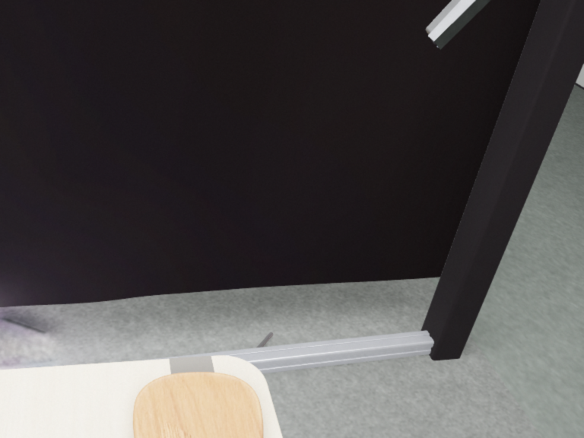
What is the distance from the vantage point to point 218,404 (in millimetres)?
369

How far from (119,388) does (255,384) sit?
0.270 ft

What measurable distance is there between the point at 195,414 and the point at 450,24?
24.9cm

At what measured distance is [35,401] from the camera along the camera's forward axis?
35.6 centimetres

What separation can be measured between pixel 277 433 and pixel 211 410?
4.0 centimetres

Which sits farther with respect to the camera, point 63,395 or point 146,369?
point 146,369

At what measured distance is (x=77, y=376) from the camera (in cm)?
37.5

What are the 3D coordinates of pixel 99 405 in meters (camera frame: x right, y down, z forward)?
(-0.110, 0.107, 0.360)

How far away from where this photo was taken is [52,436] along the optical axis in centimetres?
33.8

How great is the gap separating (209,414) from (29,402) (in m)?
0.101

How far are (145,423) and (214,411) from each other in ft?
0.129

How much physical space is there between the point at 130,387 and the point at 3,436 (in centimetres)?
7.2

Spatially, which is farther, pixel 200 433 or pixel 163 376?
pixel 163 376

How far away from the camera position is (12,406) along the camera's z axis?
35.0 centimetres

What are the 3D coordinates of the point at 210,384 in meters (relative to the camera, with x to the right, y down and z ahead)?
(-0.050, 0.100, 0.381)

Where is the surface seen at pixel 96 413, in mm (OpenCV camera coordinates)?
(-110, 110, 355)

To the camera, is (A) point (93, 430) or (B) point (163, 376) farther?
(B) point (163, 376)

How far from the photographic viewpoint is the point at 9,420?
342 mm

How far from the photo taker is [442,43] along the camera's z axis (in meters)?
0.255

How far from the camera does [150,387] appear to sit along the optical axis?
1.218ft

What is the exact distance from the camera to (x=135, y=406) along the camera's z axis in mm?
357
